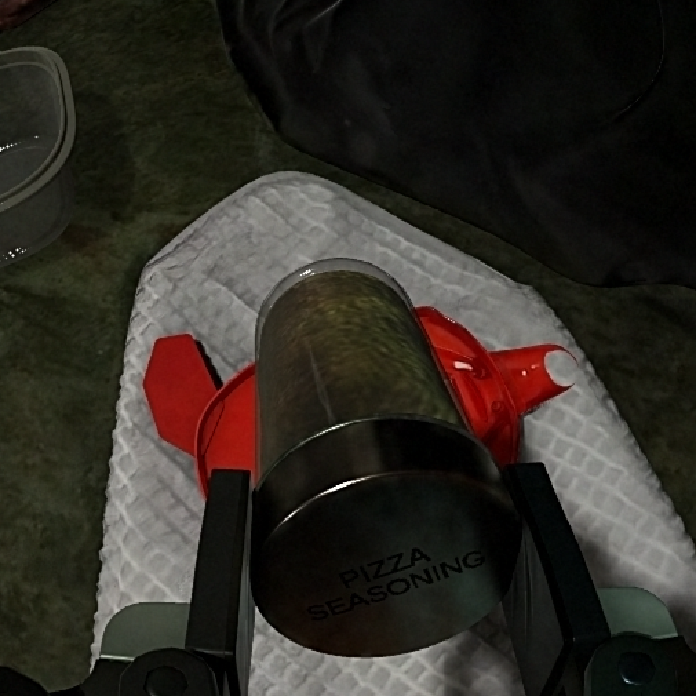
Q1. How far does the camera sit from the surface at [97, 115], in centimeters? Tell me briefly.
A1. 53.8 cm or so.

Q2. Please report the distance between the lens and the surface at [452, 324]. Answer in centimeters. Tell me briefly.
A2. About 38.9 cm from the camera.

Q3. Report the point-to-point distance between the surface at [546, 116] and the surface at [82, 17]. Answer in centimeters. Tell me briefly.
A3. 49.5 cm

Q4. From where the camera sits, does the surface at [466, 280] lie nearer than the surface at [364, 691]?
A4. Nope

